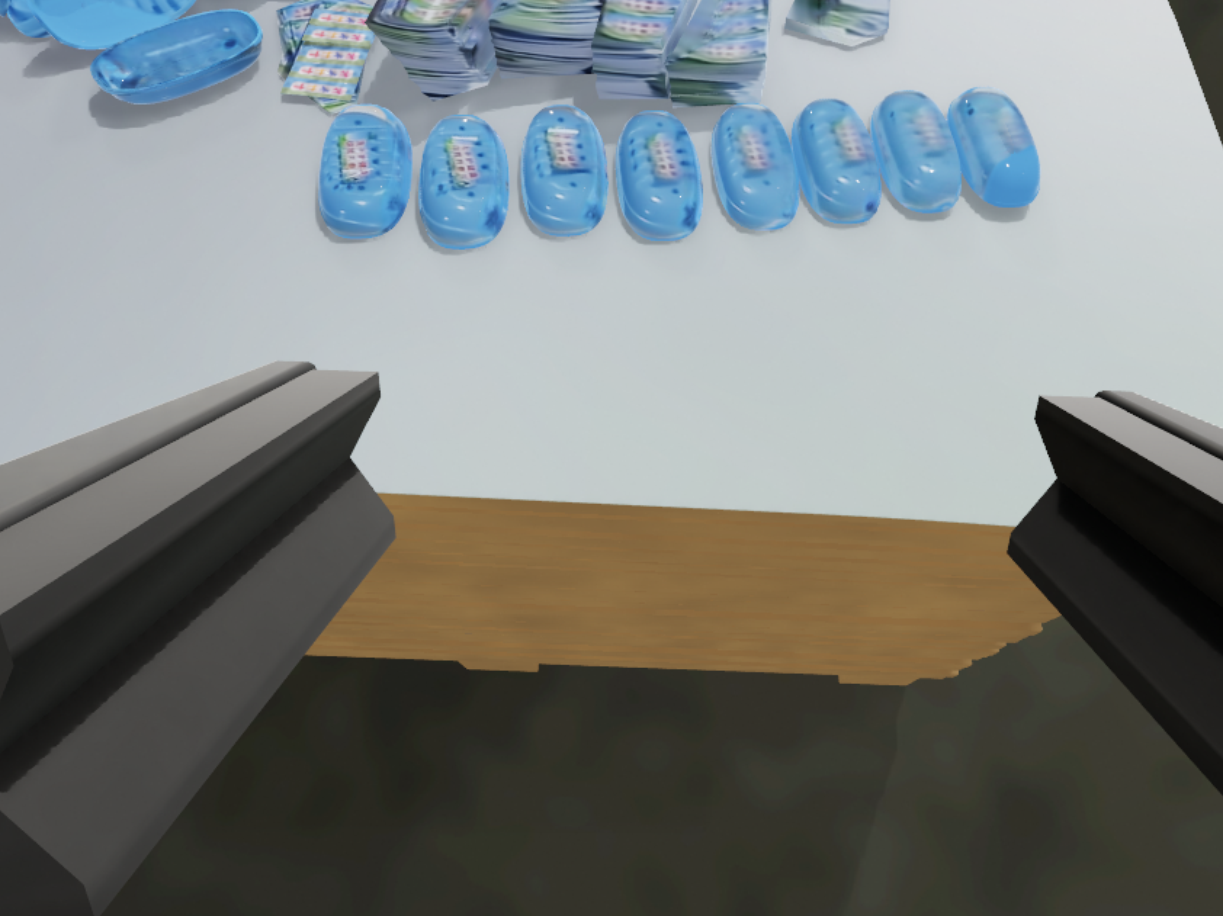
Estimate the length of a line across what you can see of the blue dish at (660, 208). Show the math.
Real span ~ 5.9 cm
Opposite edges: (616, 175), (701, 175)
Apparent span = 701 - 616 = 85 px
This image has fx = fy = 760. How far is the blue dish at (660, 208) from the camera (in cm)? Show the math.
Depth = focal length * real span / apparent span = 760 * 5.9 / 85 = 52.8 cm
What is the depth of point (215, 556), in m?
0.063
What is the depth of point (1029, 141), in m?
0.553
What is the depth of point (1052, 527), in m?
0.093
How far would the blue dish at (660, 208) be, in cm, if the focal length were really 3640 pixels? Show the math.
Depth = focal length * real span / apparent span = 3640 * 5.9 / 85 = 252.7 cm
